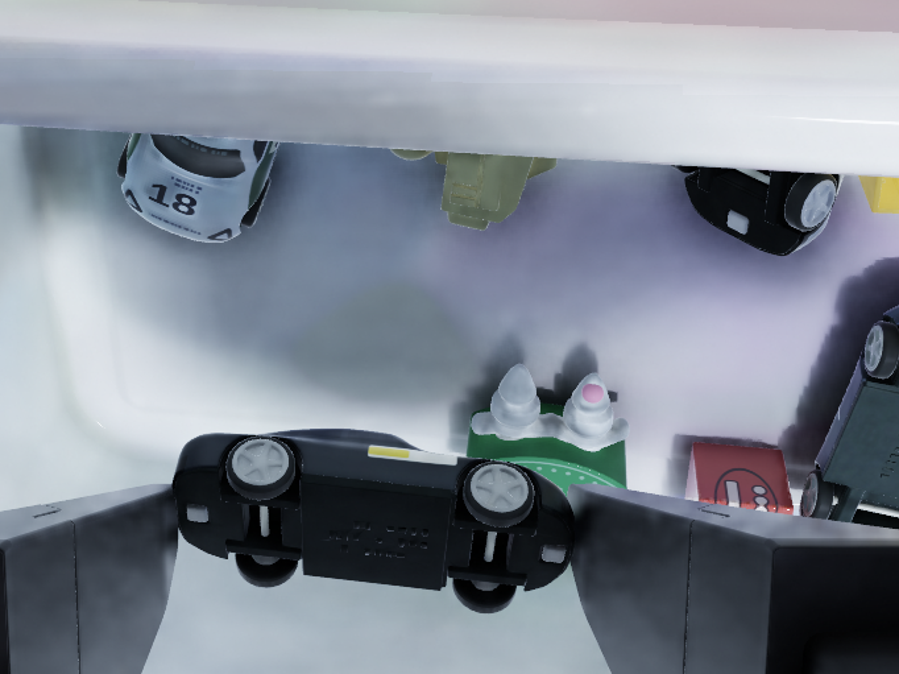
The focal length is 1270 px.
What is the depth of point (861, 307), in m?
0.239
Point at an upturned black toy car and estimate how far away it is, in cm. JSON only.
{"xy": [404, 525], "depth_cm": 18.7}
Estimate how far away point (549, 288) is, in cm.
24.8
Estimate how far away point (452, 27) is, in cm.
9.9
